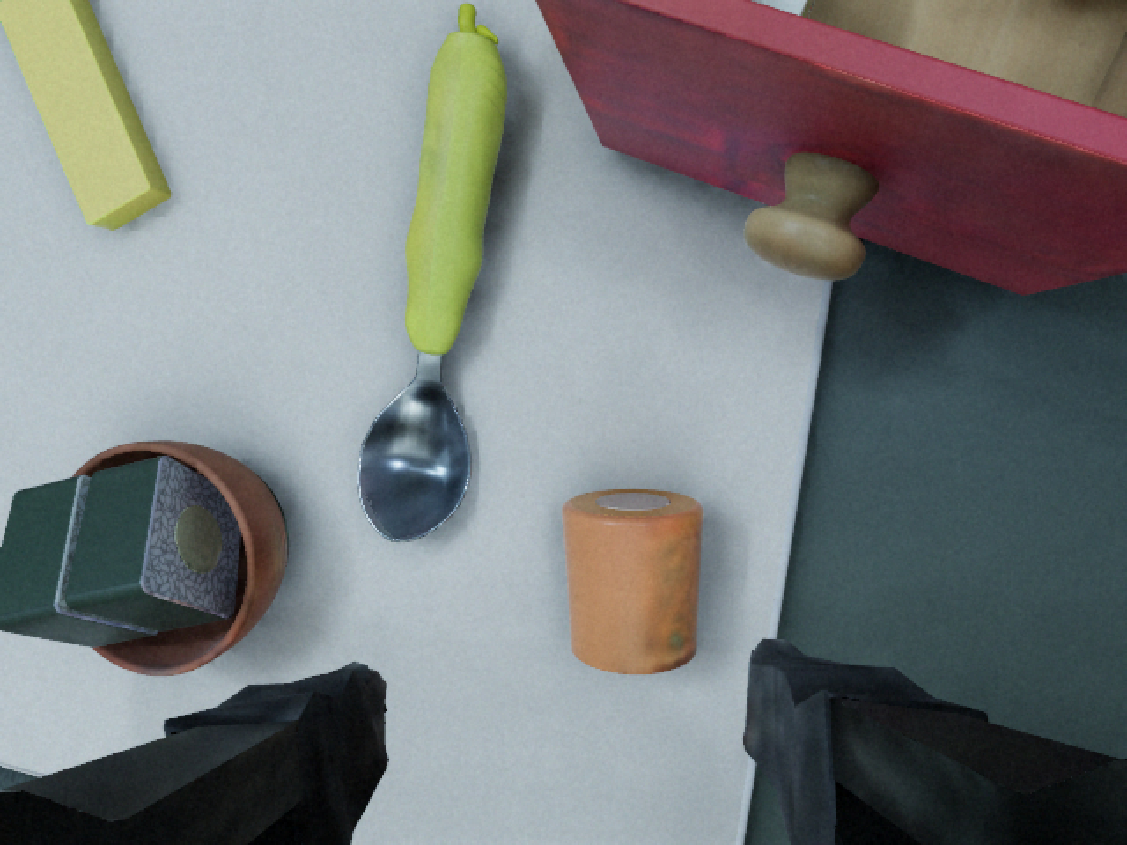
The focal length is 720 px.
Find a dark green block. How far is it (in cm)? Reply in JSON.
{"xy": [34, 583], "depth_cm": 17.6}
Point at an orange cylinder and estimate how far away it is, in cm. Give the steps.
Location: (643, 580)
Opposite edges: (633, 489), (633, 674)
Size in the image = 674 - 489 = 185 px
Real size ≈ 4.7 cm
Depth = focal length × real size / size in the image = 720 × 4.7 / 185 = 18.3 cm
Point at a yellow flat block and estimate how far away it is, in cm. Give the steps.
Location: (48, 66)
Opposite edges: (43, 121), (125, 86)
Size in the image = √((125 - 43)² + (121 - 86)²) = 89 px
Real size ≈ 2.6 cm
Depth = focal length × real size / size in the image = 720 × 2.6 / 89 = 21.0 cm
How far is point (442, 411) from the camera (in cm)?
20.7
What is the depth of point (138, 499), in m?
0.18
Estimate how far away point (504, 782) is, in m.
0.21
